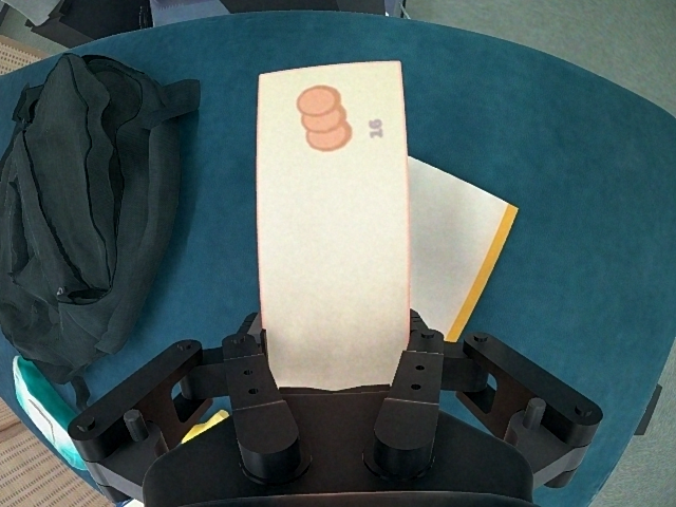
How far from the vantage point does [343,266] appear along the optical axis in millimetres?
114

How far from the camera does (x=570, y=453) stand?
0.056m

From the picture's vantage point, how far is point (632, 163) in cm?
19.7

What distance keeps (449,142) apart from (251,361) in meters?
0.212

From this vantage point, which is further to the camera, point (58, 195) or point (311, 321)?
point (58, 195)

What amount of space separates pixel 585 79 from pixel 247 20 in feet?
1.024

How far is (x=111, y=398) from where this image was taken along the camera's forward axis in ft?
0.226

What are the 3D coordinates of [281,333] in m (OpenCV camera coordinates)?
(-0.021, 0.030, 0.120)

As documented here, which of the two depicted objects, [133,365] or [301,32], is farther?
[133,365]

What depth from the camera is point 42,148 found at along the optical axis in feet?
0.795

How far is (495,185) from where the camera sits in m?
0.224

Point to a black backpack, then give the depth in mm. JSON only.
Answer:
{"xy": [70, 232], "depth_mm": 253}

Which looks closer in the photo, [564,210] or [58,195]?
[564,210]

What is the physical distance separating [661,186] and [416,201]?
24.3 centimetres

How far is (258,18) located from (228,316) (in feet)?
0.906

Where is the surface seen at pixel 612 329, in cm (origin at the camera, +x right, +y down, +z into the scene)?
(23.8, 6.6, 21.1)

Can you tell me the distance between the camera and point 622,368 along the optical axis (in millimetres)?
209

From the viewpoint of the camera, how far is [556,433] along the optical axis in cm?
6.2
